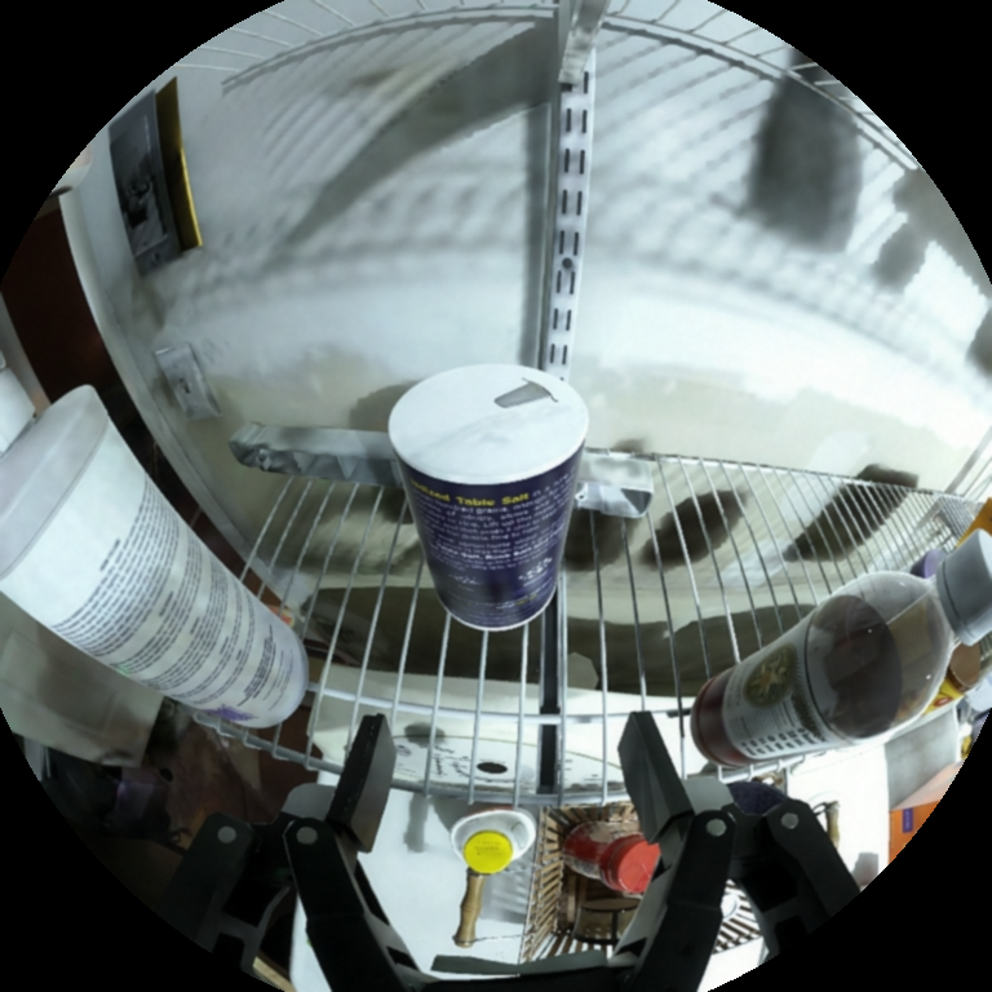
How should the TCP move, along its own three axes, to reach the long grey bar at (345, 461)?
Answer: To get to the long grey bar at (345, 461): 13.6 cm left, 4.0 cm up and 22.8 cm forward.
Is the gripper lined up with the dark blue cylindrical container at (526, 424) to within 5 cm?
Answer: no
How far in front of the end effector tip, along its axis, is the dark blue cylindrical container at (526, 424)?
Answer: 7.1 cm forward.
what in-plane offset gets the end effector aligned with the surface at (572, 278) in the wrist cam view
Answer: That's 5.4 cm right and 18.5 cm up.
Is the surface at (709, 289) within a radius of 50 cm around the gripper fingertips?
Answer: yes
